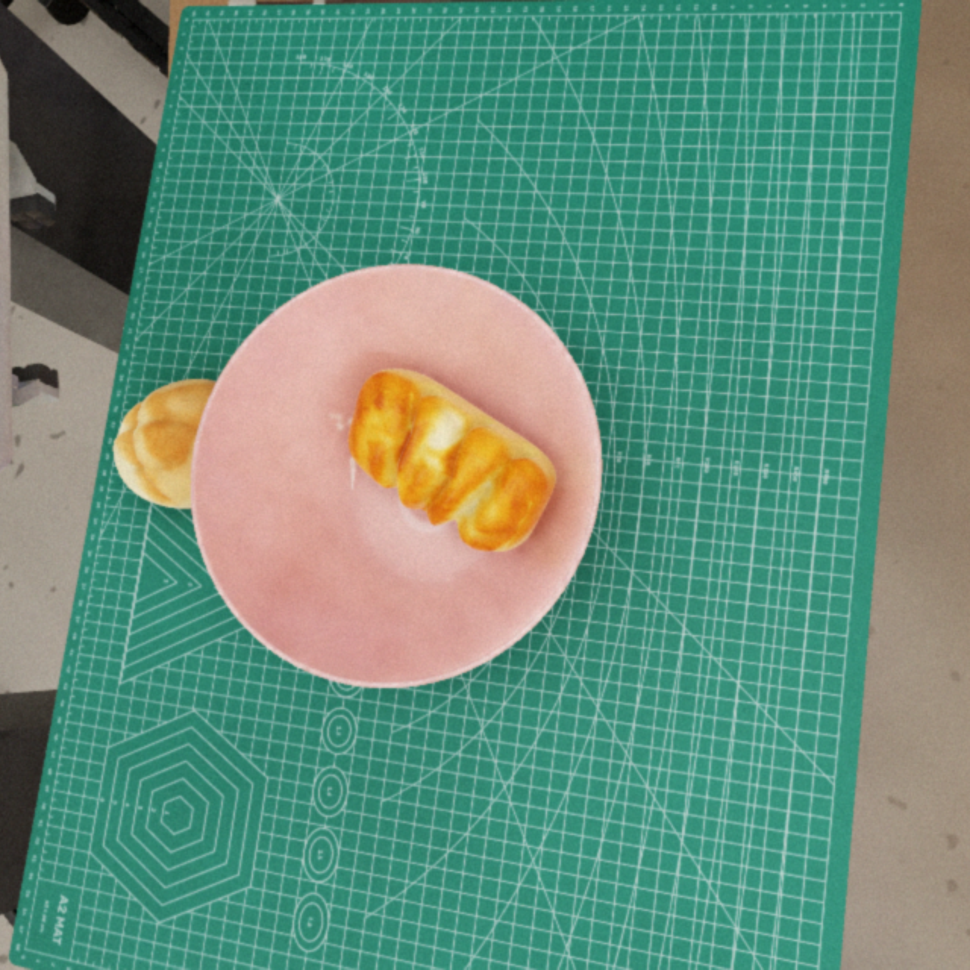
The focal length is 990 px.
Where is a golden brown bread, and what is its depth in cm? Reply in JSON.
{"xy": [400, 422], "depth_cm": 50.7}
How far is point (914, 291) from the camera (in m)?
1.26
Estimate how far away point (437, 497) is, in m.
0.50
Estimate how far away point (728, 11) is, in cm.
56.3
